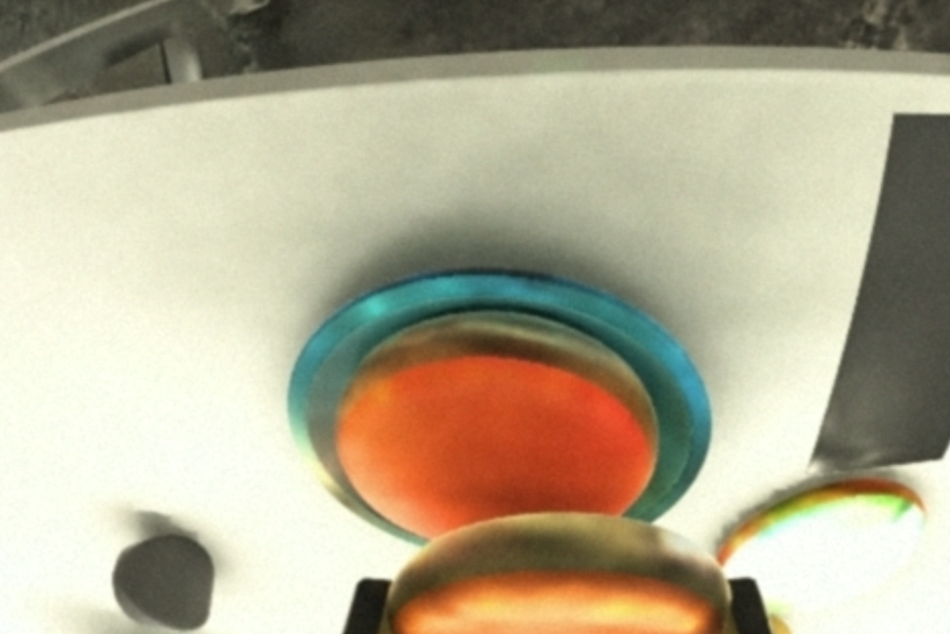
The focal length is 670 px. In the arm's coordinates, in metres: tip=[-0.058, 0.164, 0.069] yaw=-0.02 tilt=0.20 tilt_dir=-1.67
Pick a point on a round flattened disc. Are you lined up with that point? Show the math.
Round flattened disc: at (808, 573)
Spot straight below the gripper: (558, 512)
Gap right in the picture ≈ 0.080 m
Gap up in the picture ≈ -0.059 m
Picture right, in the arm's axes = (cos(yaw), sin(yaw)) = (cos(-0.02), sin(-0.02)) = (1.000, -0.020)
Picture up, in the arm's axes = (-sin(yaw), cos(yaw)) = (0.020, 1.000)
Move = gap right × picture right + gap up × picture up = 0.080 × (1.000, -0.020) + (-0.059) × (0.020, 1.000) = (0.079, -0.061) m
Goal = tip + move = (-0.058, 0.164) + (0.079, -0.061) = (0.021, 0.103) m
Length of the move = √(0.079² + (-0.061)²) = 0.100 m
Lined up (within 0.02 m)? 0.100 ≥ 0.02, so no
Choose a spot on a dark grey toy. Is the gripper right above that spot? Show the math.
Dark grey toy: at (151, 590)
Spot straight below the gripper: (558, 512)
Gap right in the picture ≈ -0.136 m
Gap up in the picture ≈ -0.067 m
Picture right, in the arm's axes = (cos(yaw), sin(yaw)) = (cos(-0.02), sin(-0.02)) = (1.000, -0.020)
Picture up, in the arm's axes = (-sin(yaw), cos(yaw)) = (0.020, 1.000)
Move = gap right × picture right + gap up × picture up = -0.136 × (1.000, -0.020) + (-0.067) × (0.020, 1.000) = (-0.137, -0.064) m
Goal = tip + move = (-0.058, 0.164) + (-0.137, -0.064) = (-0.195, 0.100) m
Length of the move = √((-0.137)² + (-0.064)²) = 0.151 m
Lined up (within 0.02 m)? 0.151 ≥ 0.02, so no
